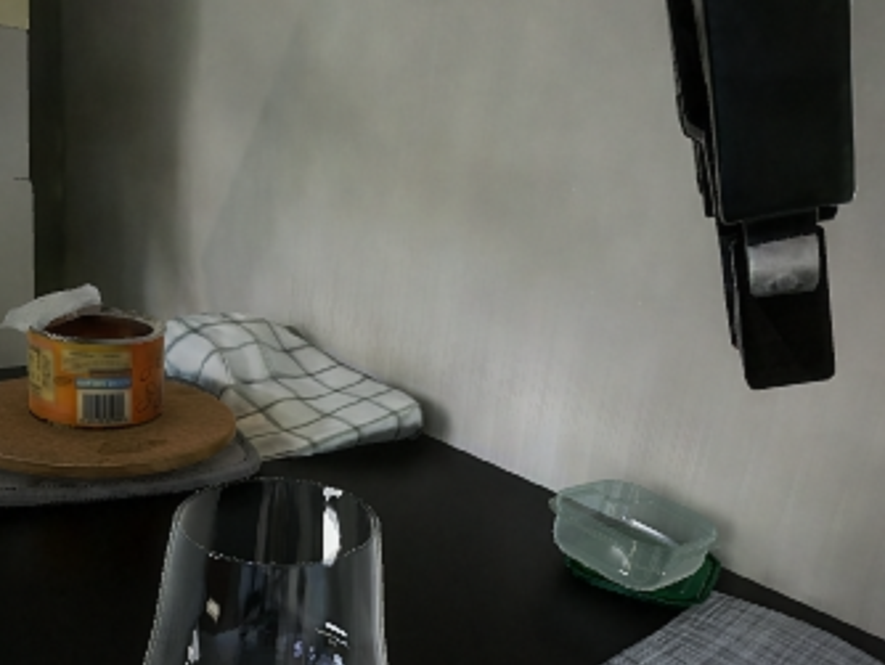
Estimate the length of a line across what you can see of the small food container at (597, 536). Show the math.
Real size: about 9.6 cm
Opposite edges: (556, 497), (699, 568)
Size in pixels = sqrt((699 - 556)^2 + (568 - 497)^2) = 160 px
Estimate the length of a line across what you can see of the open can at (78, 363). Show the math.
Real size: about 8.6 cm
Opposite edges: (29, 377), (163, 341)
Size in pixels = sqrt((163 - 29)^2 + (377 - 341)^2) = 139 px
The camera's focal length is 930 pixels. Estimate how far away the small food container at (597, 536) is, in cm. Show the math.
Distance from the camera = focal length * real size / size in pixels = 930 * 9.6 / 160 = 55.8 cm
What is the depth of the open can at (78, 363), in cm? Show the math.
Distance from the camera = focal length * real size / size in pixels = 930 * 8.6 / 139 = 57.5 cm
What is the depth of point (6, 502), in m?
0.53
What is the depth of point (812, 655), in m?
0.50
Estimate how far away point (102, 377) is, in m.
0.60
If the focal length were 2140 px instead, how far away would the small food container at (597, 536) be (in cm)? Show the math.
Distance from the camera = focal length * real size / size in pixels = 2140 * 9.6 / 160 = 128.4 cm
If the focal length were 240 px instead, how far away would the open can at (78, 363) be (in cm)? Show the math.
Distance from the camera = focal length * real size / size in pixels = 240 * 8.6 / 139 = 14.8 cm
